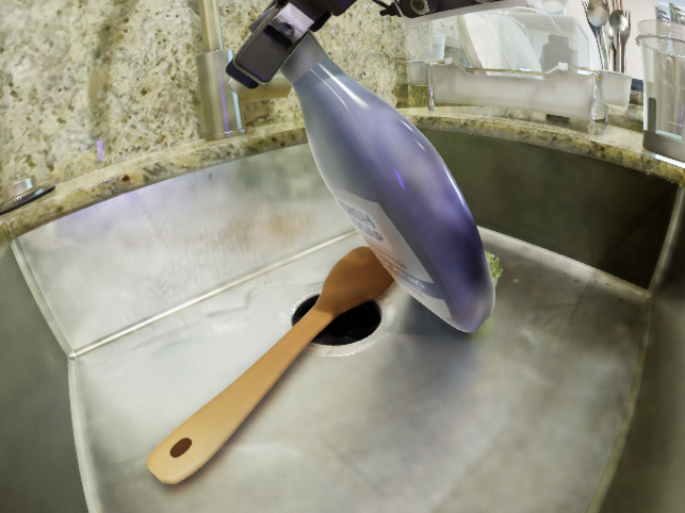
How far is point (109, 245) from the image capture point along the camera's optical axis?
0.254 metres

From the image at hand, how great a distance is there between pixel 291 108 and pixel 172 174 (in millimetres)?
260

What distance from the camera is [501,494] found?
14.4cm

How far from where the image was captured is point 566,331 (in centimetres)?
25.9

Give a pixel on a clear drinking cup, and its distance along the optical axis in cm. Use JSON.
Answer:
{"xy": [661, 109], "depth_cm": 23.1}

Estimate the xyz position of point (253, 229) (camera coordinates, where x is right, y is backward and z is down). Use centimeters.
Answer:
(-9.8, -35.8, -3.0)

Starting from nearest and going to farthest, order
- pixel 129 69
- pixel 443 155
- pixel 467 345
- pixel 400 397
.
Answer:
pixel 400 397, pixel 467 345, pixel 129 69, pixel 443 155

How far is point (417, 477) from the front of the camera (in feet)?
0.538

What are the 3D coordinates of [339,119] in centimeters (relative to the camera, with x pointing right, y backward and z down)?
(-0.1, -16.6, -7.2)

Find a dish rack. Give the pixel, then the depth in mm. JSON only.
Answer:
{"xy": [549, 95], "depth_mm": 383}

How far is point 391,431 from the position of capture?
19.7cm

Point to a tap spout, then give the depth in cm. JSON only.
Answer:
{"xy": [210, 19], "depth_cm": 29.5}

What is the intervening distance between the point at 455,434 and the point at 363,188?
0.543 ft

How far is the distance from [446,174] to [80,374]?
34.7cm

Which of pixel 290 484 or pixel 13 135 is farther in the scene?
pixel 13 135

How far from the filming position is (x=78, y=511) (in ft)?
0.348

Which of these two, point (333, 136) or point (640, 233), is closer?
point (333, 136)

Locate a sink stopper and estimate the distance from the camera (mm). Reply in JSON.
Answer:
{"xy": [27, 193], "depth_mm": 215}

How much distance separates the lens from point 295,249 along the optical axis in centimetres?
40.8

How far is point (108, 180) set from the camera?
0.786ft

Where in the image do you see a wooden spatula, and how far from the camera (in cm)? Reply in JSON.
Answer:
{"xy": [209, 429], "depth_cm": 18.8}

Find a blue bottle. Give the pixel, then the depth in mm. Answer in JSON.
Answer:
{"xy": [378, 177], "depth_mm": 173}

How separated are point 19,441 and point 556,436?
12.53 inches
